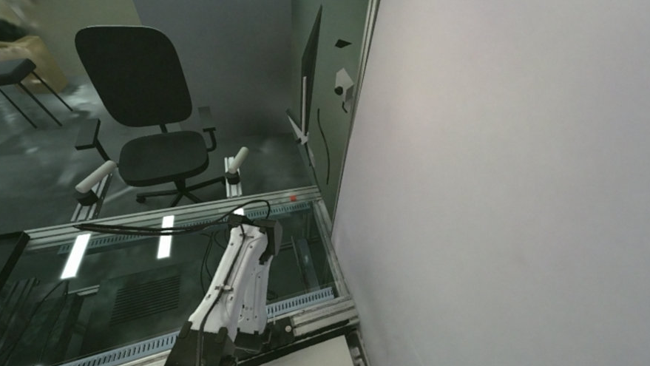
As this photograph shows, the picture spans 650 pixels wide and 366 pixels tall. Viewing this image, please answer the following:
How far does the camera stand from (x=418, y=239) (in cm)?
40.9

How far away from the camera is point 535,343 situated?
0.243 m

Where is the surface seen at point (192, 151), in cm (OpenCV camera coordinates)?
(-86.0, -20.8, 169.0)

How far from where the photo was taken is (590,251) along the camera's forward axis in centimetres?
18.8

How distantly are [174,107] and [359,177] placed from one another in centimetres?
160.2

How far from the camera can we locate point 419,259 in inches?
16.35

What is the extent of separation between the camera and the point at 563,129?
0.639 ft

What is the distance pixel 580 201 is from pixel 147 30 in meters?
1.922

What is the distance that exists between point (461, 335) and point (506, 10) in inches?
15.76

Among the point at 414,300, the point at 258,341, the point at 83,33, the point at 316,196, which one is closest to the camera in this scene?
the point at 414,300

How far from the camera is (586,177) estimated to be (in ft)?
0.604

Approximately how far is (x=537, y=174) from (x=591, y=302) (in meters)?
0.112

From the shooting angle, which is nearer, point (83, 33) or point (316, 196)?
point (316, 196)

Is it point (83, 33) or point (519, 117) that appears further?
point (83, 33)

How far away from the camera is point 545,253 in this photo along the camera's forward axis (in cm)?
22.1

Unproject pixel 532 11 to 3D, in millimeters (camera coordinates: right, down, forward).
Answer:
(182, -149, 206)

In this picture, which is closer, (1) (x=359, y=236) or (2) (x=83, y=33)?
(1) (x=359, y=236)

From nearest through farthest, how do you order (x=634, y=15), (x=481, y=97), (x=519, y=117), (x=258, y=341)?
(x=634, y=15), (x=519, y=117), (x=481, y=97), (x=258, y=341)

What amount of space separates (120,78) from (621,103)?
2.002 metres

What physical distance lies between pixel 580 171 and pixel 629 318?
113 mm

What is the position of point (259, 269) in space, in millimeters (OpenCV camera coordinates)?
(-136, 187, 543)

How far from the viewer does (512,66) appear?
22.8cm

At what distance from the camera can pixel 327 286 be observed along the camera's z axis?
127.3cm
